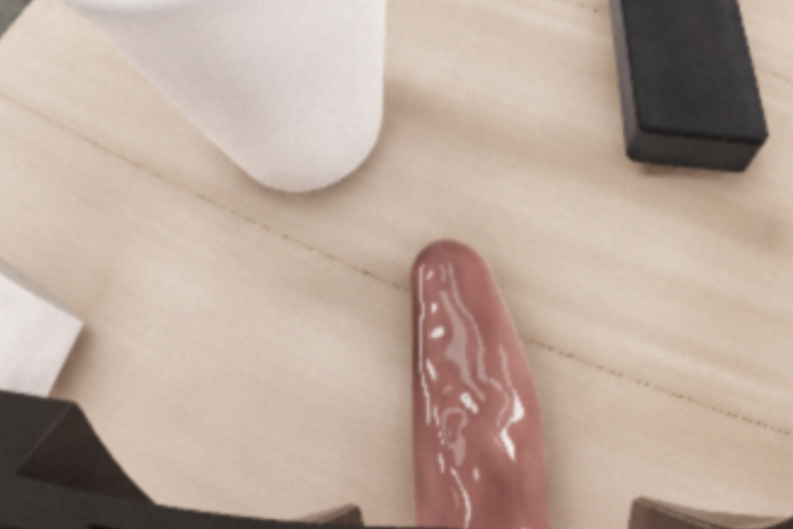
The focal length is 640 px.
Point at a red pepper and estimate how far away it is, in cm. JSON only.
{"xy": [471, 396], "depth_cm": 17.8}
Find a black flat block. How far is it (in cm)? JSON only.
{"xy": [685, 35], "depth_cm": 24.9}
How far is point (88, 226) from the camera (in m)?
0.243
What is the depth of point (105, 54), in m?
0.288
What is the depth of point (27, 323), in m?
0.183
